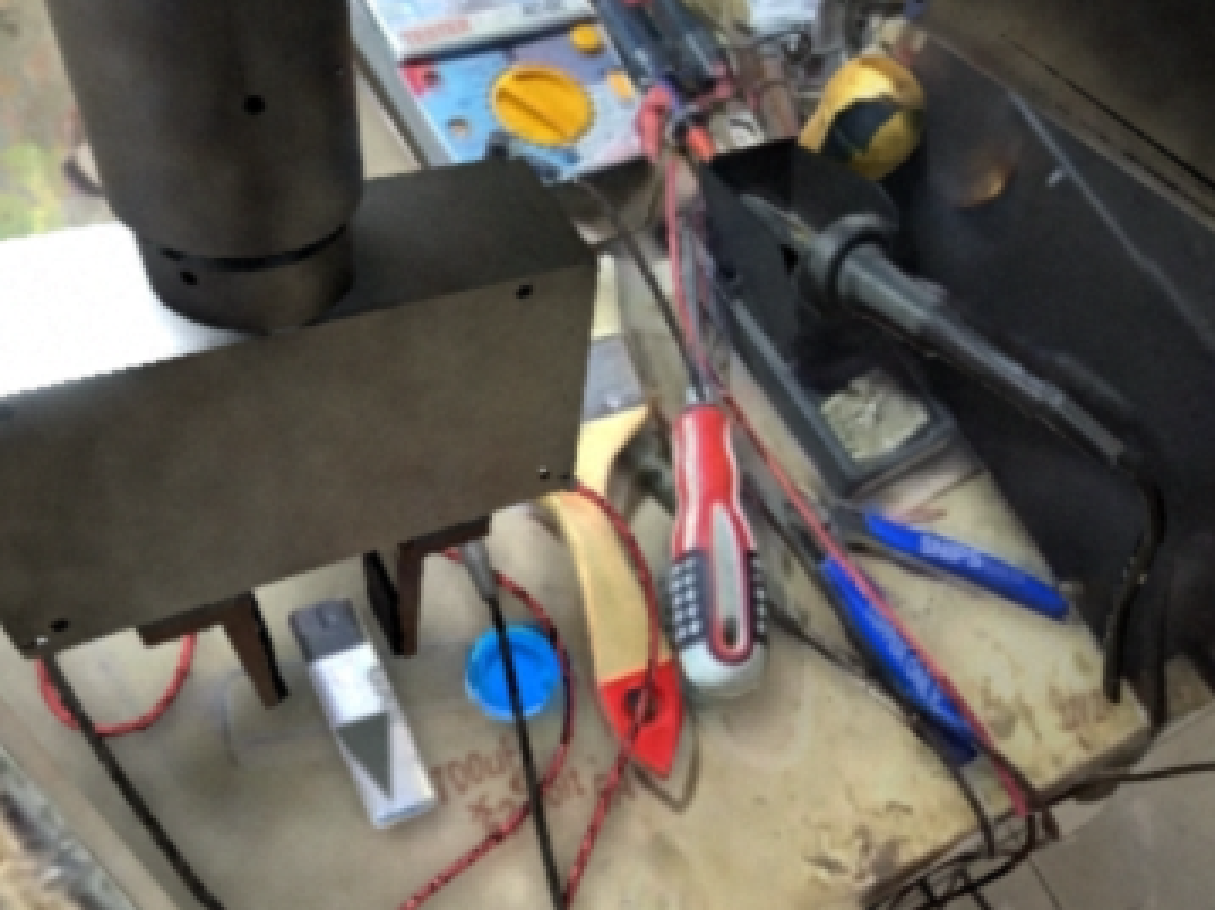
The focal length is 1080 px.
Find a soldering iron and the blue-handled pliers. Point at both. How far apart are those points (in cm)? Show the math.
Soldering iron: pixel (839, 286), depth ≈ 42.1 cm
Blue-handled pliers: pixel (948, 558), depth ≈ 43.4 cm
Offset across the image ≈ 11.5 cm
Depth offset = 43.4 - 42.1 = 1.3 cm
Straight-line distance = √(offset across the image² + depth offset²) = √(11.5² + 1.3²) = 11.6 cm
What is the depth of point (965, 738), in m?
0.400
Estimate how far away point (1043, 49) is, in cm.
17.3
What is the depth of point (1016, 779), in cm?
40.1
